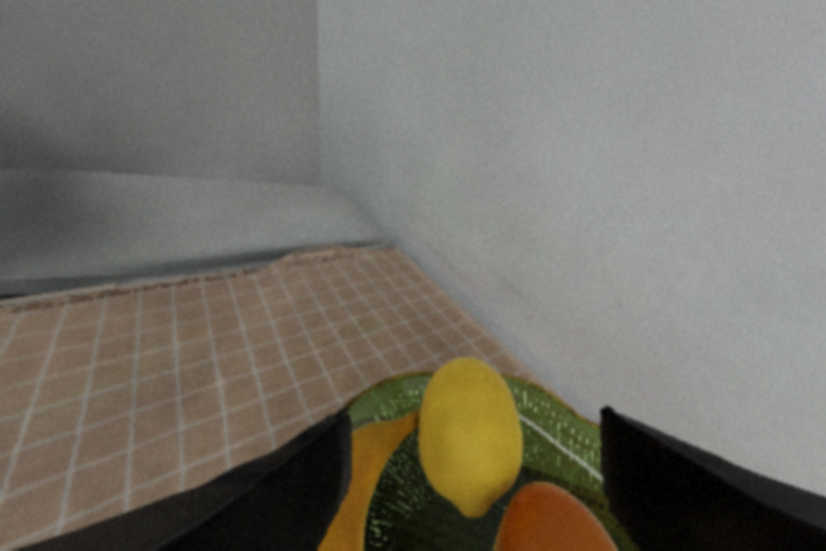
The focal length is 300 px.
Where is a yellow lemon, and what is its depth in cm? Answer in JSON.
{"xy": [462, 463], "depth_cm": 15.7}
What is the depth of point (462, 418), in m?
0.167
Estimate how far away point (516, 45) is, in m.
0.452
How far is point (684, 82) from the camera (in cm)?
31.1
